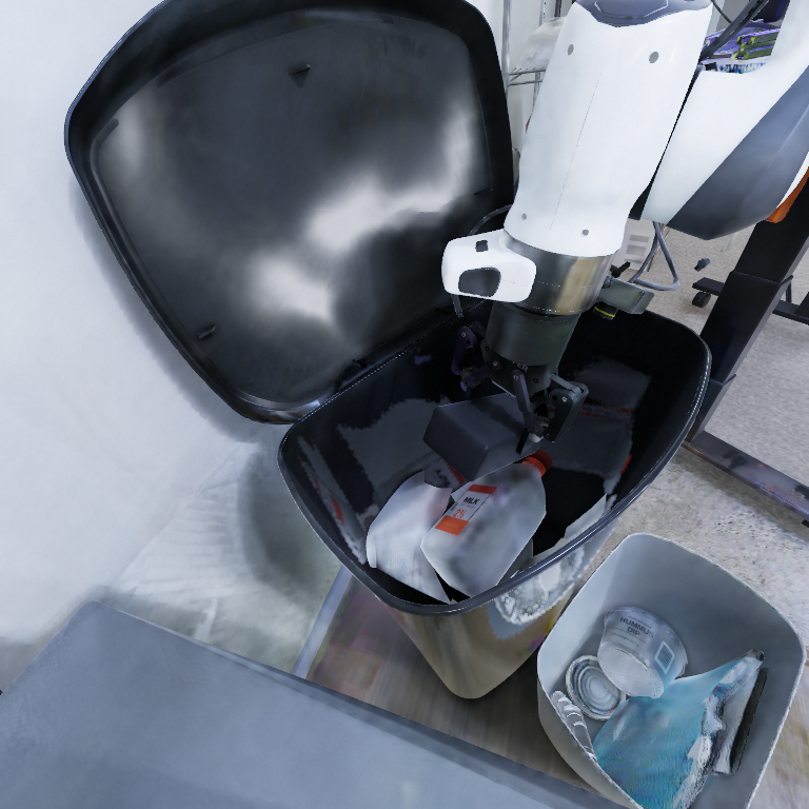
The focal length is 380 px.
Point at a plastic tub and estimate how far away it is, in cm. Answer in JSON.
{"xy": [644, 637], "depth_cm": 58.4}
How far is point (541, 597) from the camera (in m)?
0.328
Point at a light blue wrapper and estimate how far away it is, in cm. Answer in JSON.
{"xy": [684, 747], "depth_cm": 45.9}
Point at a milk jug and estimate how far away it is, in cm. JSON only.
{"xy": [467, 527], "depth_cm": 56.1}
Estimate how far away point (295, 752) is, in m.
0.152
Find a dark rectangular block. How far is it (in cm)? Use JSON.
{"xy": [462, 425], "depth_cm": 38.5}
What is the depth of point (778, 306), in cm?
121.9
